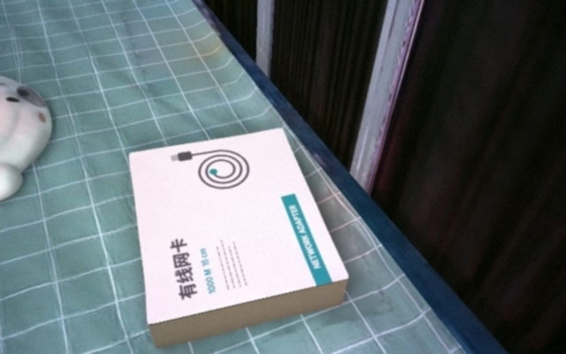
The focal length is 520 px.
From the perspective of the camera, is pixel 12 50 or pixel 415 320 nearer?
pixel 415 320

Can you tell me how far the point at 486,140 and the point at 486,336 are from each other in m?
0.258

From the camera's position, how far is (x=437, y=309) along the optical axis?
18.48 inches

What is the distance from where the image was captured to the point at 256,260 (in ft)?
1.452

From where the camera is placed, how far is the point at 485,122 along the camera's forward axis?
605 millimetres

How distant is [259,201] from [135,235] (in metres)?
0.126

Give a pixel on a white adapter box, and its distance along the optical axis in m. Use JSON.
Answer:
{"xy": [240, 227], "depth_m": 0.469}

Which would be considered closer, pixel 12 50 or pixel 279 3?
pixel 12 50

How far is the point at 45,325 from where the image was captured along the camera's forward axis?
43.0 cm

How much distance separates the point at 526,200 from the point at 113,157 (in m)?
0.505

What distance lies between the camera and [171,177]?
20.07 inches

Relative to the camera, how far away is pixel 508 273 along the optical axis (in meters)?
0.740

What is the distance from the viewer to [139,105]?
0.640 m

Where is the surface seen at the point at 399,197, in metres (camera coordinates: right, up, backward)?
(0.168, -0.030, -0.743)

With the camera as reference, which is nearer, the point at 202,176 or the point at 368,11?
the point at 202,176

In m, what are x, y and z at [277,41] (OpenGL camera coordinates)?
(-0.012, 0.287, -1.090)

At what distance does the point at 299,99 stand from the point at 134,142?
478 mm

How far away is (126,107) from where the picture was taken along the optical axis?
25.11 inches
